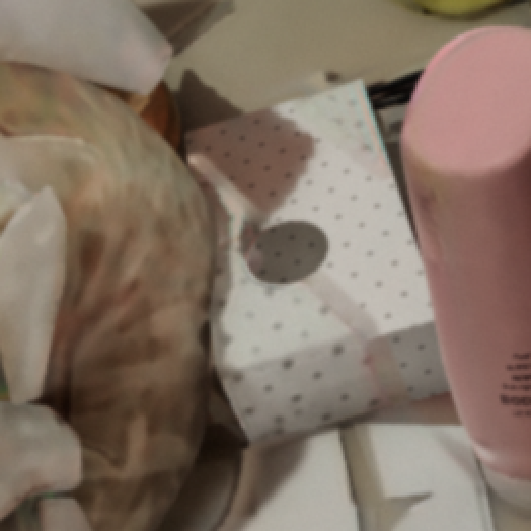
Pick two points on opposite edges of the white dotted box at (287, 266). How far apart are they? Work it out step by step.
True size ≈ 7.6 cm
Edges: (212, 287), (412, 233)
Apparent size = sqrt((412 - 212)^2 + (287 - 233)^2) = 207 px
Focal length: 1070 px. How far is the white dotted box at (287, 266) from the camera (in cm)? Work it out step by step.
Depth = focal length * true size / apparent size = 1070 * 7.6 / 207 = 39.3 cm
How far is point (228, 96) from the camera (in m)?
0.533
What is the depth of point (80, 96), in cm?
38.1
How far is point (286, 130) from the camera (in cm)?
43.8
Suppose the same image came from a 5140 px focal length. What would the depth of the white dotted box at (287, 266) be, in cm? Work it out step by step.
Depth = focal length * true size / apparent size = 5140 * 7.6 / 207 = 188.7 cm
